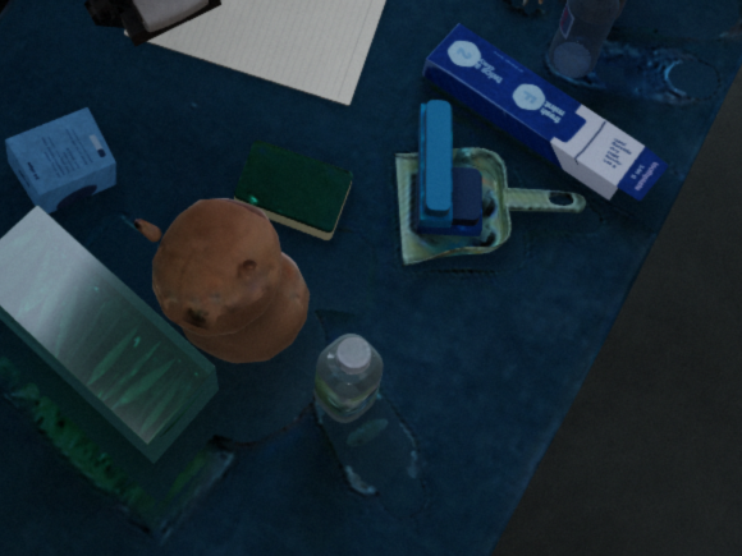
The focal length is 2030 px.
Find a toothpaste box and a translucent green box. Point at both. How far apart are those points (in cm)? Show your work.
Toothpaste box: at (613, 159), depth: about 217.0 cm
Translucent green box: at (102, 340), depth: about 197.3 cm
Gap across the image: about 55.1 cm
Depth gap = 217.0 - 197.3 = 19.7 cm
Straight-line distance = sqrt(gap across the image^2 + depth gap^2) = sqrt(55.1^2 + 19.7^2) = 58.5 cm
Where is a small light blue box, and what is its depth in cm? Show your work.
Pixel: (51, 179)
Opposite edges: (19, 179), (105, 142)
Apparent size = sqrt((105 - 19)^2 + (179 - 142)^2) = 94 px
True size: about 9.9 cm
Distance from the camera = focal length * true size / apparent size = 2030 * 9.9 / 94 = 213.8 cm
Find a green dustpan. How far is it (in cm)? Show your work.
Pixel: (407, 165)
Opposite edges: (486, 149), (495, 249)
Apparent size = sqrt((495 - 486)^2 + (249 - 149)^2) = 100 px
True size: about 10.9 cm
Distance from the camera = focal length * true size / apparent size = 2030 * 10.9 / 100 = 221.3 cm
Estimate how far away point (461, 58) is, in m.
2.194
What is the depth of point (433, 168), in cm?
211.9
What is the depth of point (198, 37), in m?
2.206
